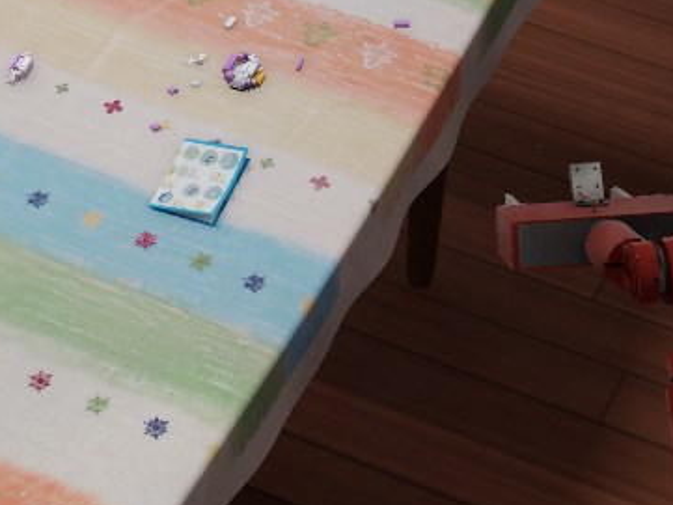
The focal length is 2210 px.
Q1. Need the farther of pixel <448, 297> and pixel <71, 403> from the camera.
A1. That's pixel <448, 297>.

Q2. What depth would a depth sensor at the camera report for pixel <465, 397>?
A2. About 2.98 m from the camera.

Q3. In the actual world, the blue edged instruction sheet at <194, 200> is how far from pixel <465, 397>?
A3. Somewhere around 0.90 m.

